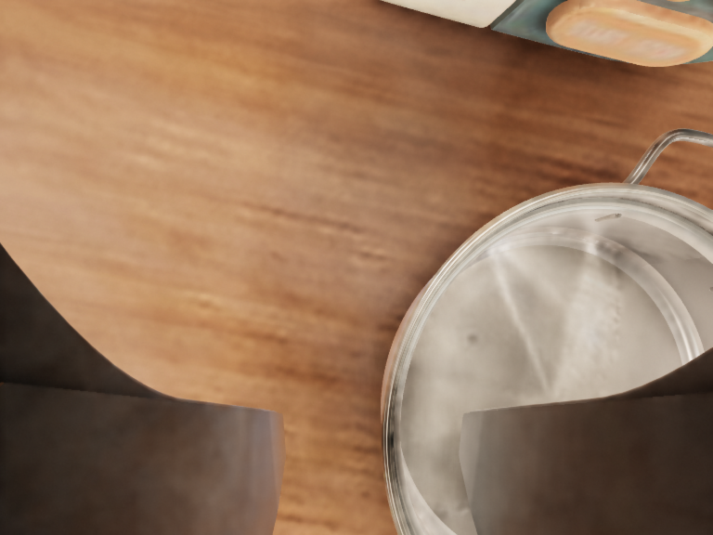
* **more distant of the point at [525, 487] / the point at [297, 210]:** the point at [297, 210]
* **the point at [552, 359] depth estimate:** 14 cm
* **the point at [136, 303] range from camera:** 13 cm
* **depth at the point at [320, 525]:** 13 cm
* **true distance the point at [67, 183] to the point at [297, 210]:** 5 cm
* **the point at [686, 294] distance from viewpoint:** 14 cm
